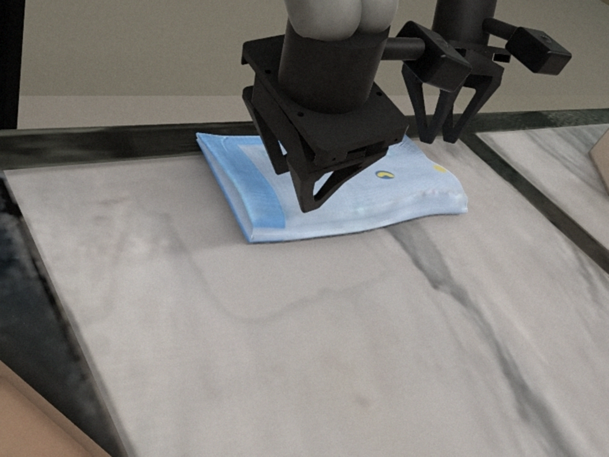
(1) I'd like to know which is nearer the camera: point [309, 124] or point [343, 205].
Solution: point [309, 124]
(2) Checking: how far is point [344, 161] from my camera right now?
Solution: ~34.3 cm
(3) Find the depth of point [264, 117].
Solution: ~35.3 cm
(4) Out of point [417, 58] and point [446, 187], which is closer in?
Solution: point [417, 58]
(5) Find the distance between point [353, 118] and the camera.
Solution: ~32.7 cm
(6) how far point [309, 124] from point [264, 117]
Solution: ~4.6 cm
